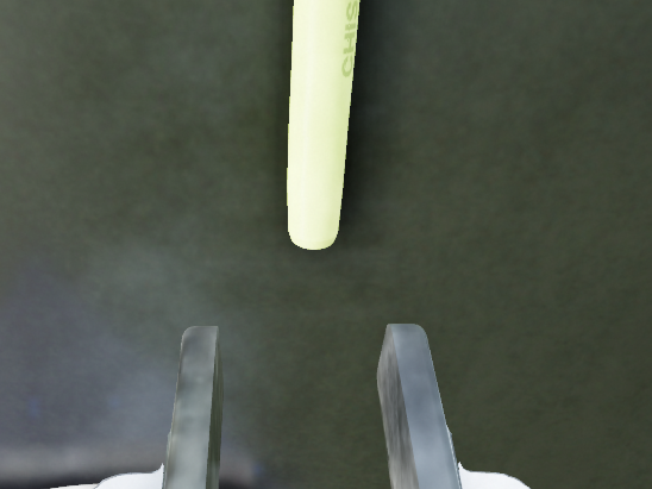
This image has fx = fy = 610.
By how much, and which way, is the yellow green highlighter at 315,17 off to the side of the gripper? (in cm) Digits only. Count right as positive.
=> 0.3
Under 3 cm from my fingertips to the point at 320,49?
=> No.
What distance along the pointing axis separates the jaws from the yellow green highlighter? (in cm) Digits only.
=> 5.2
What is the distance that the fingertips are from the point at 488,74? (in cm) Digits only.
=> 8.1
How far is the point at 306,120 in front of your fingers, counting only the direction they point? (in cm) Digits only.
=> 4.7
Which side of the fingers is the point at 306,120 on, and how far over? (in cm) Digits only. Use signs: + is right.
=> 0.2
